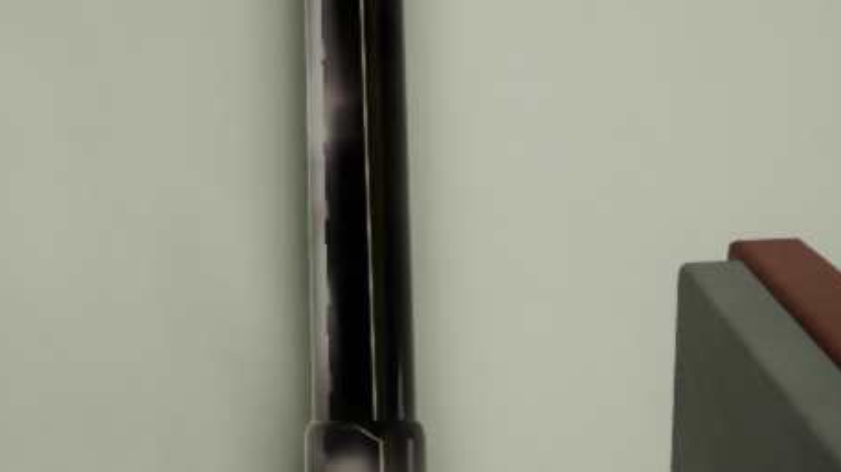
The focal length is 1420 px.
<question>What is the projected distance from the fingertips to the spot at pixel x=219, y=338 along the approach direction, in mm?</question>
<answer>76 mm</answer>
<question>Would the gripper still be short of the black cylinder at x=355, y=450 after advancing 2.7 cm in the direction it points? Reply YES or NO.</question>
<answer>YES</answer>
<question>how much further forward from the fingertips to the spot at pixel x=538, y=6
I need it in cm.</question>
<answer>9.2 cm</answer>
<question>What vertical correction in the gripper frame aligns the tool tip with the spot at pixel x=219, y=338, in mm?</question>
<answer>down by 27 mm</answer>
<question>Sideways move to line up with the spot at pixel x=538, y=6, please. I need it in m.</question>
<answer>right by 0.029 m</answer>
